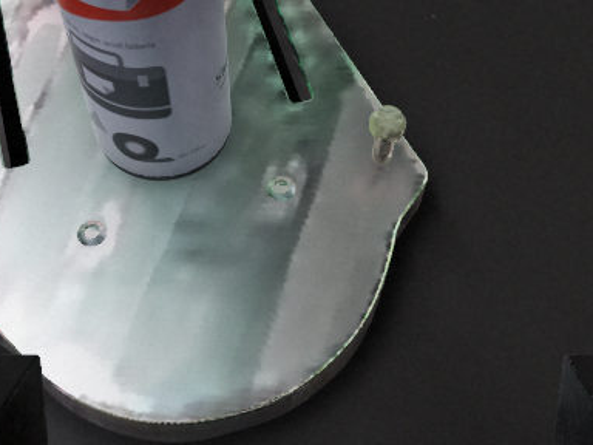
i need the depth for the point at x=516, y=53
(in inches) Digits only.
15.7

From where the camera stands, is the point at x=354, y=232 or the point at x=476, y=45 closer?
point at x=354, y=232

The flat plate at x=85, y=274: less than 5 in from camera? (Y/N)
N.

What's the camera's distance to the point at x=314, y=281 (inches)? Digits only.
12.5

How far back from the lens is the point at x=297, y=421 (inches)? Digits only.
12.3

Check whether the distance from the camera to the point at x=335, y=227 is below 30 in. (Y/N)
Y.

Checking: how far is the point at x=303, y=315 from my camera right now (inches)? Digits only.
12.2

